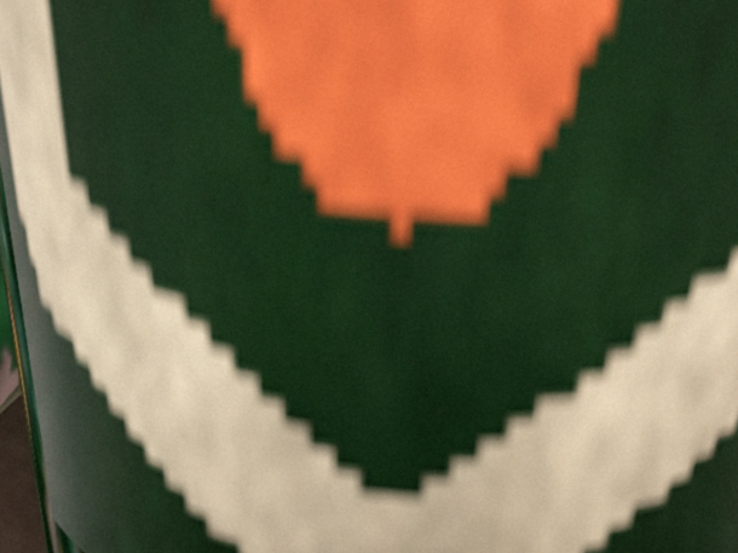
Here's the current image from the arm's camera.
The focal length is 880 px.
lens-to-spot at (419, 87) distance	4 cm
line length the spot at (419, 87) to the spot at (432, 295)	1 cm
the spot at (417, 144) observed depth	4 cm
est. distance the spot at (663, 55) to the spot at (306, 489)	3 cm
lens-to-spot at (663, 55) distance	4 cm
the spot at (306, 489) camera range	4 cm
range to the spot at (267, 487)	5 cm
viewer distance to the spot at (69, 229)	5 cm
